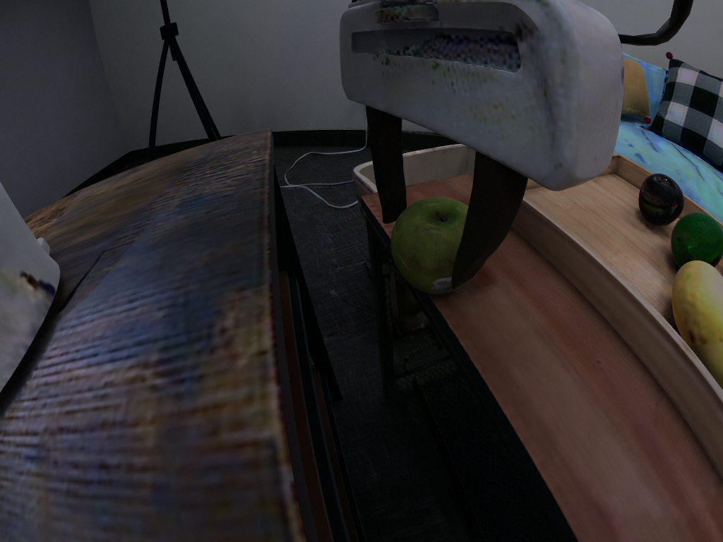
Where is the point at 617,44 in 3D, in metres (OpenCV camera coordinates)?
(0.093, -0.082, 0.067)

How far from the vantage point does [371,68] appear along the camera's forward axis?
0.567ft

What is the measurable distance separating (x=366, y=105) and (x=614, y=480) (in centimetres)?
28.7

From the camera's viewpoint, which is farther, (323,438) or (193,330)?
(323,438)

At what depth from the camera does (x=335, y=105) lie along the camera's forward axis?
171.8 cm

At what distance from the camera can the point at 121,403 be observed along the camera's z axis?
8.2 cm

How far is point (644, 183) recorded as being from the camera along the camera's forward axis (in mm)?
261

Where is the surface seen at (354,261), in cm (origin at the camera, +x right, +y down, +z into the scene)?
(-2.2, -3.1, 103.3)

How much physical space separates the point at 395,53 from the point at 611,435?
0.257 m

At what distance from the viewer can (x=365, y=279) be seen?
963mm

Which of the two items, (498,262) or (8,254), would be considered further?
(498,262)

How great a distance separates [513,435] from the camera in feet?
0.498

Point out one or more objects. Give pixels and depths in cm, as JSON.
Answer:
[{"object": "black plum", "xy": [654, 197], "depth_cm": 24.5}]

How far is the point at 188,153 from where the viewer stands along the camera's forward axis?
0.291 meters

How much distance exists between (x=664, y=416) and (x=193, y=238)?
31.5 cm

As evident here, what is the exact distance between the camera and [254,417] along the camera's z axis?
0.266ft

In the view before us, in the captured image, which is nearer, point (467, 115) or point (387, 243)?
point (467, 115)

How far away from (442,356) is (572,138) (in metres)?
0.593
